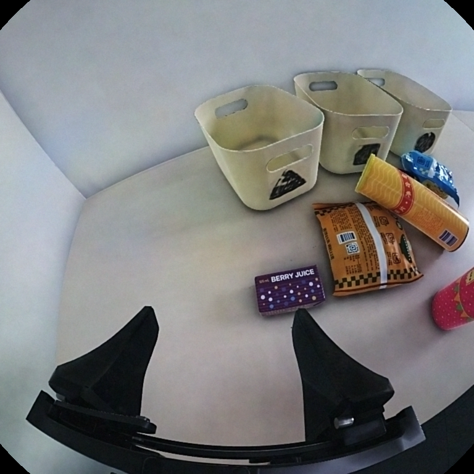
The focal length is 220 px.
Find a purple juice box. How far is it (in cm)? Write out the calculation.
Location: (270, 289)
Edges: (256, 297), (322, 284)
Size in pixels = √((322 - 256)² + (297 - 284)²) = 67 px
Actual size ≈ 8.7 cm
Depth = focal length × actual size / size in pixels = 220 × 8.7 / 67 = 28.6 cm
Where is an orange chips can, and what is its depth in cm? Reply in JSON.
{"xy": [421, 199], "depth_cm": 23.5}
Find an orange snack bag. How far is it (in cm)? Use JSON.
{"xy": [370, 265], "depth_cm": 25.4}
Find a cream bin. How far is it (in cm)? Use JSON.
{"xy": [246, 141], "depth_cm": 49.6}
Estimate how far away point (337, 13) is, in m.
0.263
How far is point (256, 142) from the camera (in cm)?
49.7
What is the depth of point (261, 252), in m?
0.342
